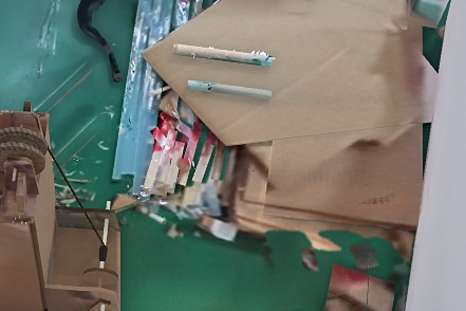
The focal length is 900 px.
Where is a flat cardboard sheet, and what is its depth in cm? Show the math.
Position in the image: (318, 52)
Edges: (154, 70), (411, 40)
Size in the image = √((411 − 154)² + (70 − 40)²) = 259 px
True size ≈ 31.0 cm
Distance = focal length × true size / size in the image = 900 × 31.0 / 259 = 107.7 cm
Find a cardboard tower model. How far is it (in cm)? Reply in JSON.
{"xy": [22, 237], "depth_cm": 74.5}
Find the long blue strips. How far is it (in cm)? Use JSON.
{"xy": [157, 8], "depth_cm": 111.6}
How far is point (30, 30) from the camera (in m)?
1.106
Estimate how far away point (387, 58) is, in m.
1.060
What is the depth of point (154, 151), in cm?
99.6
